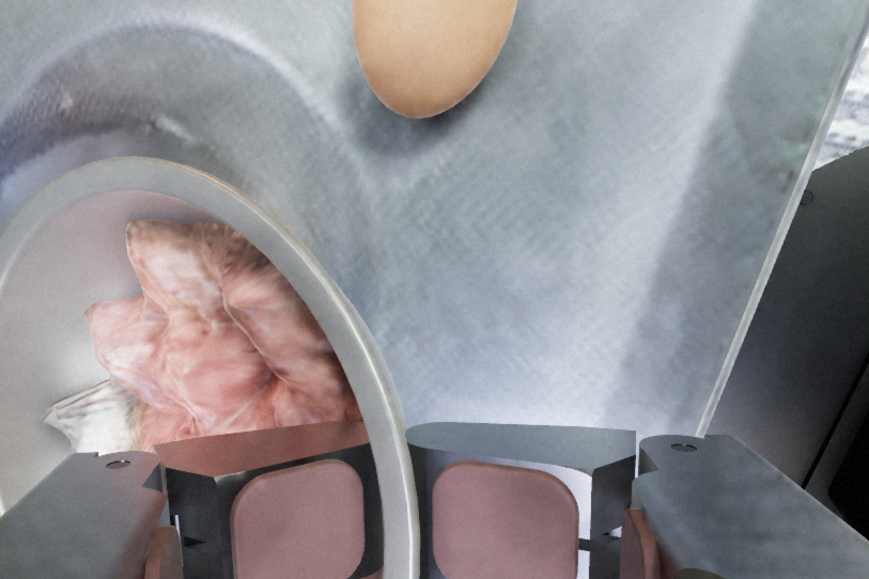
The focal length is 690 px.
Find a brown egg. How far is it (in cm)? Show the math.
Position in the image: (422, 14)
Endpoints: (351, 24), (511, 24)
Size in pixels = 511 - 351 = 160 px
Real size ≈ 4.1 cm
Distance from the camera = focal length * real size / size in pixels = 690 * 4.1 / 160 = 17.7 cm
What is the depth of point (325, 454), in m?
0.155
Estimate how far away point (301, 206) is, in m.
0.231
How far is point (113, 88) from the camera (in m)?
0.248
